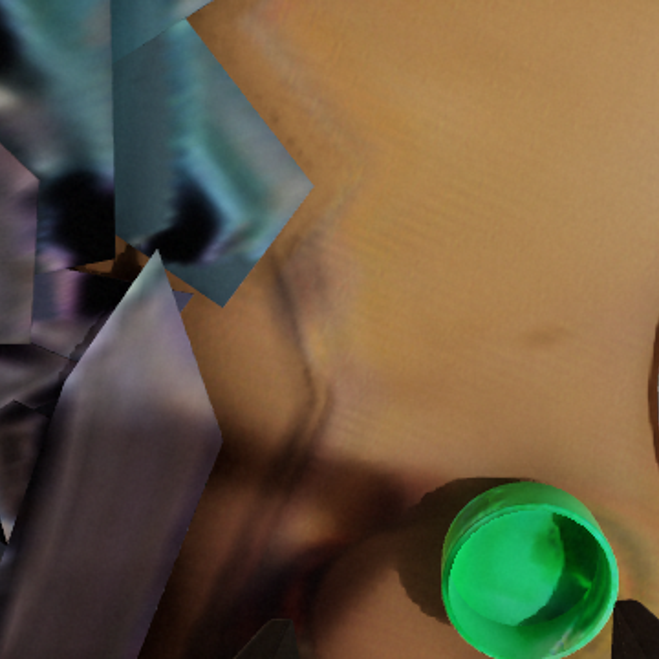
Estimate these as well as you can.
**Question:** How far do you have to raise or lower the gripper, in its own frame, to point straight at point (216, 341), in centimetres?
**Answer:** up 2.3 cm

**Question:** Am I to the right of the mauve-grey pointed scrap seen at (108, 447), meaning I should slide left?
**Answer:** yes

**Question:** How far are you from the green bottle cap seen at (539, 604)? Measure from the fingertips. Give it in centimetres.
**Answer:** 4.5 cm

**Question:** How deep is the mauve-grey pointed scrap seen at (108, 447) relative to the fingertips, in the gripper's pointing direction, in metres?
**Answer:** 0.033 m

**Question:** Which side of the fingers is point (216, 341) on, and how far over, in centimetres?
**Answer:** left 3.9 cm

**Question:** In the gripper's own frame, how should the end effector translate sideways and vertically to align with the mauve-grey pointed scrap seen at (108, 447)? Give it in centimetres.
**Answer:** left 5.5 cm, then up 1.0 cm

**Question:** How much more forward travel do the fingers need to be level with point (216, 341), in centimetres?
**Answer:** 4.6 cm

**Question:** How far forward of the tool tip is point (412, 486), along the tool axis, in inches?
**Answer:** 1.6 in

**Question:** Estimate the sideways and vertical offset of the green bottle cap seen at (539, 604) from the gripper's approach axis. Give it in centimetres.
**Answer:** right 1.7 cm, then down 2.5 cm

